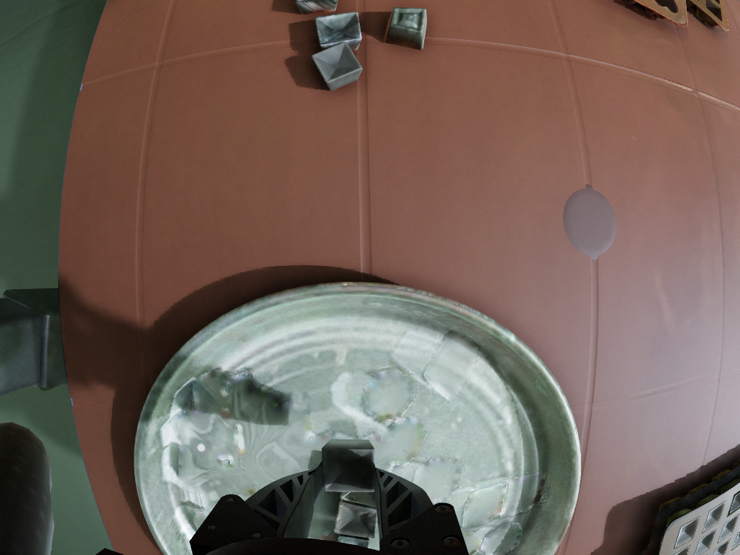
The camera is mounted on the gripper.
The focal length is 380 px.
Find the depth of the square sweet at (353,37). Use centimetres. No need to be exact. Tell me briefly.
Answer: 20 centimeters.
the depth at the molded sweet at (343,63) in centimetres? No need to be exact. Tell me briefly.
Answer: 20 centimeters.
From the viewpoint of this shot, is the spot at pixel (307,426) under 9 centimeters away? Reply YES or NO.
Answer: NO
